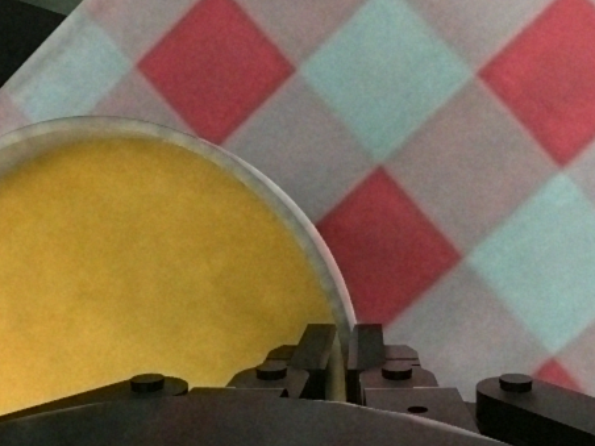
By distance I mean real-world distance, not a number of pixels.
distance between the spot at <116, 151> and the spot at <26, 366>: 5.5 centimeters
camera depth of the spot at <116, 151>: 17.7 centimeters
the spot at <216, 212> distance to camera: 17.2 centimeters
the spot at <570, 397> or the spot at <34, 209> nearer camera: The spot at <570, 397>
range to the spot at <26, 366>: 18.7 centimeters
the spot at <144, 265> camera distance: 17.8 centimeters
camera range to the spot at <245, 226>: 17.0 centimeters
